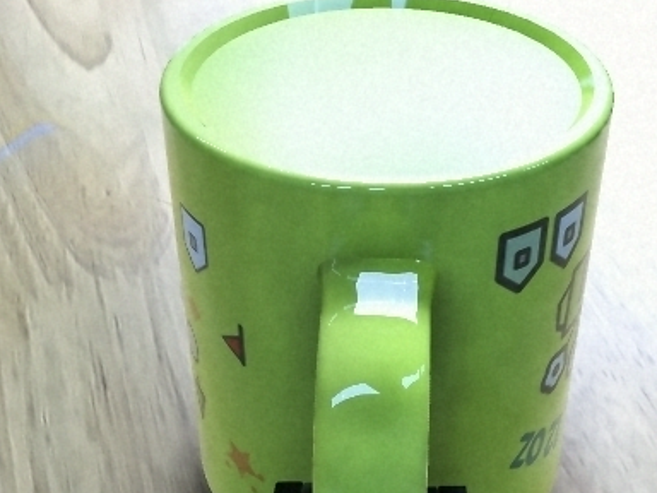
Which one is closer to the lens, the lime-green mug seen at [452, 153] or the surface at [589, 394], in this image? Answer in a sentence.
Looking at the lime-green mug seen at [452, 153] and the surface at [589, 394], what sits nearer the lens is the lime-green mug seen at [452, 153].
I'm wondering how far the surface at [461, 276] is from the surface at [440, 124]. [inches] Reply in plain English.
Straight-line distance, the surface at [440, 124] to the surface at [461, 276]: 1.1 inches.
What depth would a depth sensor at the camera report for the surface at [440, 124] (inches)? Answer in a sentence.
The distance between the lens and the surface at [440, 124] is 6.9 inches.
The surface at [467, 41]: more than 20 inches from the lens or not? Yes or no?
no
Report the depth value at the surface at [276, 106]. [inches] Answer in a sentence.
The surface at [276, 106] appears at a camera distance of 7.2 inches.
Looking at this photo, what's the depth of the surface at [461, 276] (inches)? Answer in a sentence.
The range from the camera to the surface at [461, 276] is 6.5 inches.
